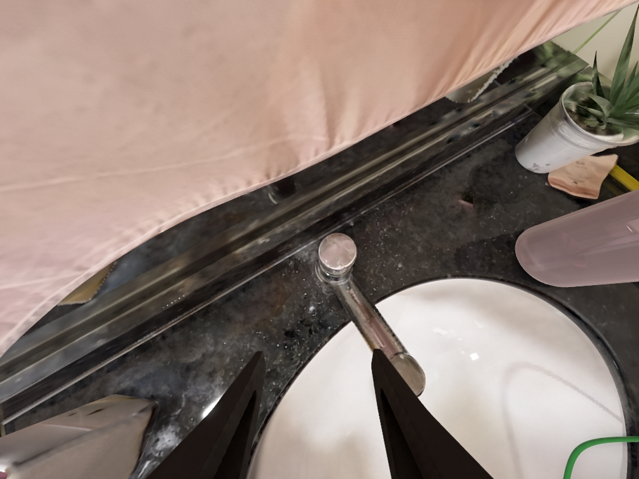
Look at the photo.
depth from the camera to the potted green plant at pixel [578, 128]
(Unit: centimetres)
About 20.3 cm.
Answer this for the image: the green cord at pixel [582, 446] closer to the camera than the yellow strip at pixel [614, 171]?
Yes.
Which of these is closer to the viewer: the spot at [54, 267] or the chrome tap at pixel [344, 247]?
The spot at [54, 267].
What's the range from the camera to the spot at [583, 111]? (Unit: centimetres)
About 22.1 cm.
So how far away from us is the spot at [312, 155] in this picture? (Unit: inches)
About 4.5 in.
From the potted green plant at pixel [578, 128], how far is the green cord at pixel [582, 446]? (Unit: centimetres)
About 30.9 cm.
